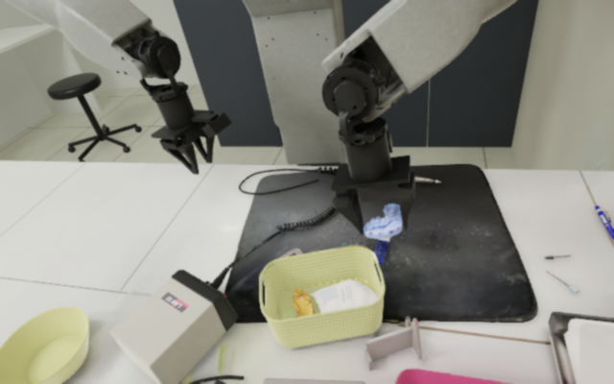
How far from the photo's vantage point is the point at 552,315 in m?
0.525

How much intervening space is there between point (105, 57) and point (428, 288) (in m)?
0.648

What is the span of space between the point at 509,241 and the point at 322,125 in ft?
1.671

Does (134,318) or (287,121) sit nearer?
(134,318)

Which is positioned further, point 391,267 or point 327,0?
point 327,0

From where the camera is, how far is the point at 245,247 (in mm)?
776

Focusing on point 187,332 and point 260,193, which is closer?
point 187,332

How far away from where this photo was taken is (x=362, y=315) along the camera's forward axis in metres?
0.546

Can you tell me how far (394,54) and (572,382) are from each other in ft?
1.433

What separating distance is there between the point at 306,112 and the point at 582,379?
74.5 centimetres

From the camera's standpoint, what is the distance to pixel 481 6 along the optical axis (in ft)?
1.500

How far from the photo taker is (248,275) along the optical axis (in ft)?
2.353

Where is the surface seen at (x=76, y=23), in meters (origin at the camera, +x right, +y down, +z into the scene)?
(-0.365, -0.266, 0.630)

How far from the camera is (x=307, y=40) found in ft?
2.877

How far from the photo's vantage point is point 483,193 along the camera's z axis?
796 mm

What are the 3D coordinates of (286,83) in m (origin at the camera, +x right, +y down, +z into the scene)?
(-0.049, -0.259, 0.946)

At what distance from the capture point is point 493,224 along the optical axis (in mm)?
726
